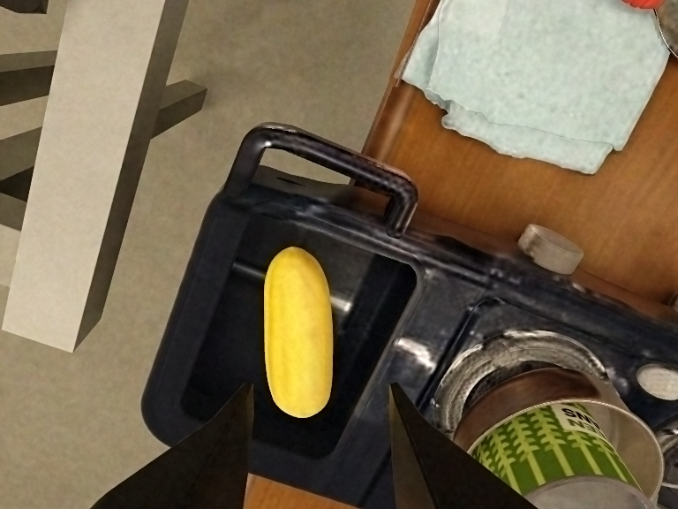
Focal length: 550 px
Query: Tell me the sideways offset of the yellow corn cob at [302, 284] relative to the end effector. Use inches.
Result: Left: 0.4 inches
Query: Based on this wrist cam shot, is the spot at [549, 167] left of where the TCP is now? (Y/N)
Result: N
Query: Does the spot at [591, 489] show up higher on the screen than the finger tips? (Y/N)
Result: N
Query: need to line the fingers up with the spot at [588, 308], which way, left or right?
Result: Right
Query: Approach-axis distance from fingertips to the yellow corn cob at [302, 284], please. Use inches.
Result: 2.8 inches
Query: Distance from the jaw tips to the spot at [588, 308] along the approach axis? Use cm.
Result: 7.2 centimetres
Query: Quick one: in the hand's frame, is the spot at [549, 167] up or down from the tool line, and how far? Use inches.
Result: Up: 3.0 inches
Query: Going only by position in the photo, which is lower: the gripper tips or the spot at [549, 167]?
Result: The gripper tips
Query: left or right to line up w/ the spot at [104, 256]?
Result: Left
